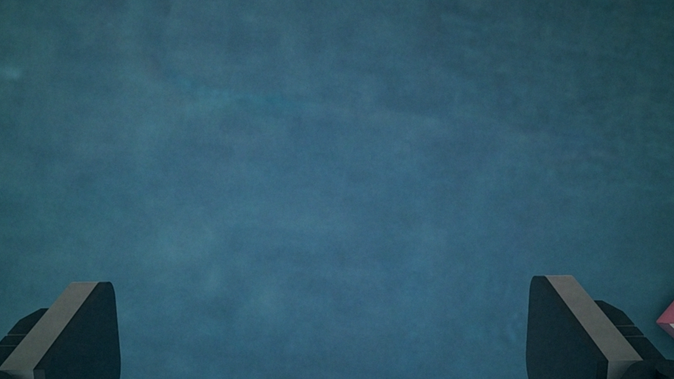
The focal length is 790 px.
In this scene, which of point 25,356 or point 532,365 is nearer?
point 25,356

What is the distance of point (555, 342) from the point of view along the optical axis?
0.440 ft

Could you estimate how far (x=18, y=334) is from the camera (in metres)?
0.133

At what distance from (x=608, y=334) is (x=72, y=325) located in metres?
0.084

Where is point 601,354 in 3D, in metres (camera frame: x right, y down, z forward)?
(0.038, 0.024, 0.115)

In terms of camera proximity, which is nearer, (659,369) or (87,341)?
(659,369)

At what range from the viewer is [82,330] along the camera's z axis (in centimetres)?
13.0

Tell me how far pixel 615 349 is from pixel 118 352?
0.295ft

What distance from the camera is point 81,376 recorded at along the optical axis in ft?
0.423

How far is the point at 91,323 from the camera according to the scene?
135 millimetres

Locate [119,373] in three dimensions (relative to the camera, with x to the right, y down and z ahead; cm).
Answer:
(-4.2, 3.5, 15.2)

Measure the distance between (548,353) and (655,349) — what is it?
0.75 inches

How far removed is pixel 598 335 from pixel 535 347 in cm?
2.7

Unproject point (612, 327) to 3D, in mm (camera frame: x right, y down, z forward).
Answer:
(43, 22, 124)

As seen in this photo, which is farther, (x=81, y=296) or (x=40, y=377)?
(x=81, y=296)

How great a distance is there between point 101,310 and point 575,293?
0.083 metres

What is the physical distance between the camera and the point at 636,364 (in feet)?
0.361

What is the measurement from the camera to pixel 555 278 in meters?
0.144

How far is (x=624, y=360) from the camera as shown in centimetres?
11.3

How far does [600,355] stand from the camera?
0.115 meters

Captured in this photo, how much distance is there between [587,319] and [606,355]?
13 mm
